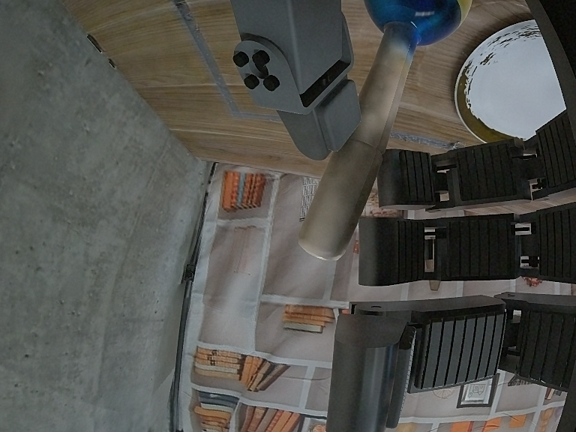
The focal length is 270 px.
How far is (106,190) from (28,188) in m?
0.188

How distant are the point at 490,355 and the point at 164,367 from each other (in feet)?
3.329

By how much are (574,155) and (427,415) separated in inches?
29.26

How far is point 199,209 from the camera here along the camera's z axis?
34.39 inches

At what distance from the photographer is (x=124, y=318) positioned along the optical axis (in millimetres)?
585

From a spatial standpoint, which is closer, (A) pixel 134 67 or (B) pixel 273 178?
(A) pixel 134 67

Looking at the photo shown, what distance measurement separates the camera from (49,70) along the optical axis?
0.276m

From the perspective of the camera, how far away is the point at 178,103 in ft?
1.671

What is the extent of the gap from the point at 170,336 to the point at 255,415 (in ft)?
1.332

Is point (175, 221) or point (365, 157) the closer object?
point (365, 157)

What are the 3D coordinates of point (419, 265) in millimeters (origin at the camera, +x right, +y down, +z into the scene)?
(46, 17, 87)

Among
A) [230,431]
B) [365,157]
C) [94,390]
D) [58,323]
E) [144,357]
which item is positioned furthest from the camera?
[144,357]

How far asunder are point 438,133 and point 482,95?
0.396 feet

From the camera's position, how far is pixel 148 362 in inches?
27.53

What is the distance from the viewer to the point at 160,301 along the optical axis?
2.430ft

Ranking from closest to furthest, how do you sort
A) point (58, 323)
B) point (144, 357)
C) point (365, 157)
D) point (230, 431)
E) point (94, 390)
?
point (365, 157), point (58, 323), point (94, 390), point (230, 431), point (144, 357)

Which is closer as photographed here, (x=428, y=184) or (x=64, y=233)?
(x=428, y=184)

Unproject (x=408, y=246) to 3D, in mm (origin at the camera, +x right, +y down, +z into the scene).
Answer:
(41, 10, 85)

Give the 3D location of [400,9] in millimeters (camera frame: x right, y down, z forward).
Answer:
(46, -85, 83)

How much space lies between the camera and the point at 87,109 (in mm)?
383

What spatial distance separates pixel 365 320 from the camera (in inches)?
2.37

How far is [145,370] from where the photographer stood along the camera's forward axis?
681 millimetres

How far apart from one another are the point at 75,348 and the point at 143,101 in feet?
1.904
